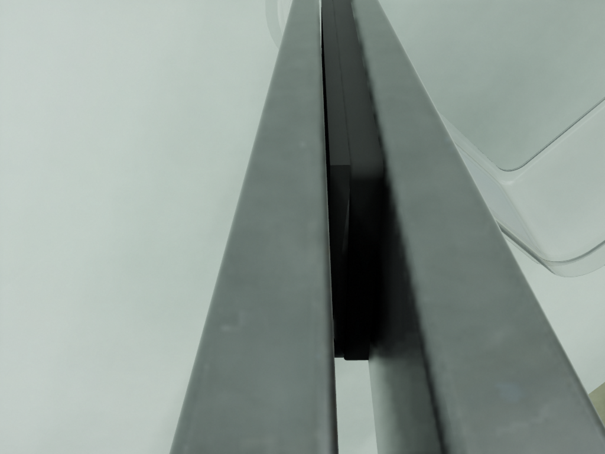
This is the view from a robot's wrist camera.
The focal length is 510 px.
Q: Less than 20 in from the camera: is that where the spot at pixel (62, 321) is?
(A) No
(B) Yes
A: B
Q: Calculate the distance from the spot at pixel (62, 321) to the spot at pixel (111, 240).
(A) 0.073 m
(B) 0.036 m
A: A
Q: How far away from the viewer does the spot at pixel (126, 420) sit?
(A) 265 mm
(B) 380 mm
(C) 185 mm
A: B
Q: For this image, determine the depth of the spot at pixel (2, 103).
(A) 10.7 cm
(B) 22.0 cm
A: B
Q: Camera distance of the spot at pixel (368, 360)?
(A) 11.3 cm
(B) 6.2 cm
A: B
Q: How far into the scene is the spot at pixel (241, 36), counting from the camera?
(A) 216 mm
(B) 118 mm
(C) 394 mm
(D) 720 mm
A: A
